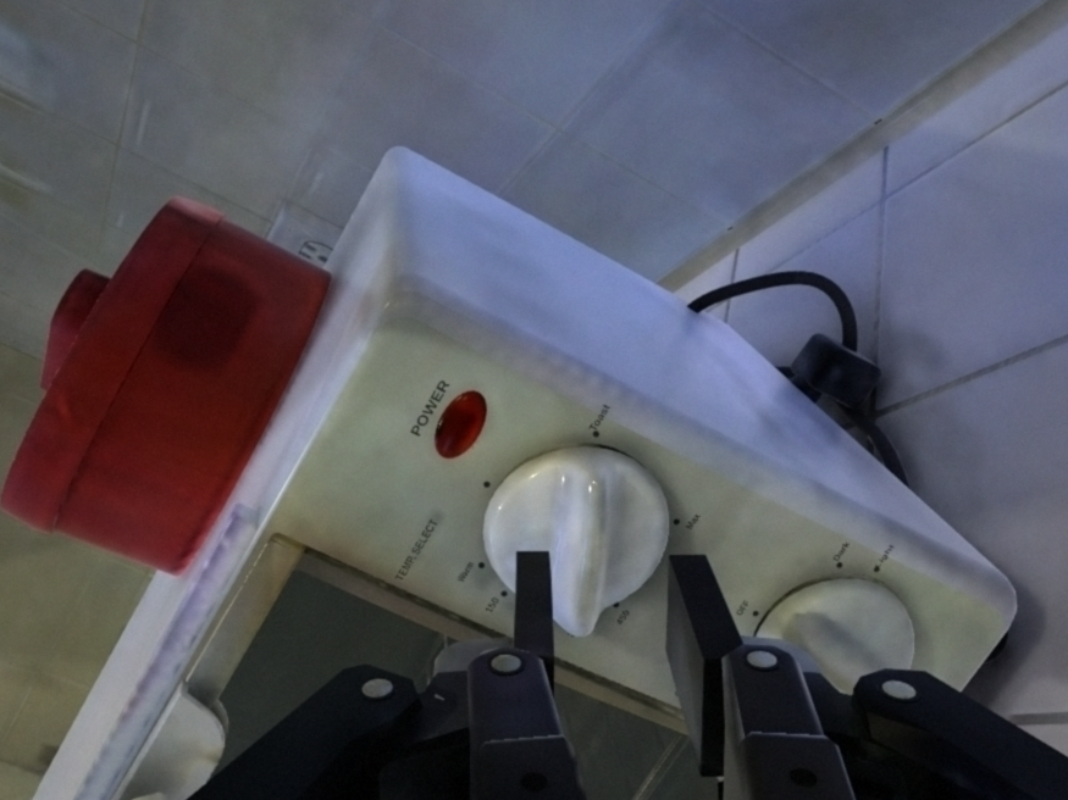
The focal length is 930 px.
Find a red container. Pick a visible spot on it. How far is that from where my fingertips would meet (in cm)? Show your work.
Where the fingertips would meet: at (605, 604), depth ~ 18.6 cm
Red container: at (127, 438), depth ~ 27.5 cm
Ahead = object depth - fingertip depth = 27.5 - 18.6 = 8.9 cm
Right of the fingertips ~ -13.3 cm
Down from the fingertips ~ -1.7 cm
Distance = sqrt(ahead**2 + right**2 + down**2) = sqrt(8.9**2 + (-13.3)**2 + (-1.7)**2) = 16.1 cm
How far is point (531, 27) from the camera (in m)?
0.447
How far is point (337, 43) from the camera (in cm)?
49.0
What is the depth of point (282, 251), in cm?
32.9
